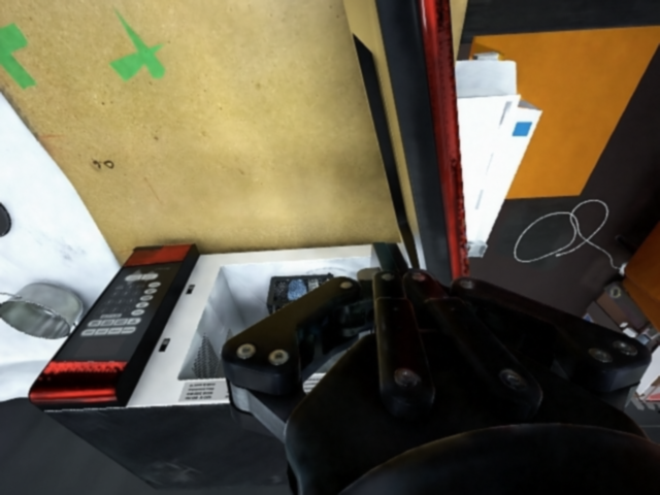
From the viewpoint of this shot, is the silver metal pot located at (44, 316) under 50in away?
yep
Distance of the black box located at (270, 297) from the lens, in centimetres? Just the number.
51
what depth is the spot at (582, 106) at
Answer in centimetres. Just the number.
111
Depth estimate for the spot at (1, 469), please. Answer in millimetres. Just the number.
696
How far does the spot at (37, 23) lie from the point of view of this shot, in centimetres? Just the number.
36
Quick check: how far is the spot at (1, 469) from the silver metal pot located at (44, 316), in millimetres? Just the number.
376
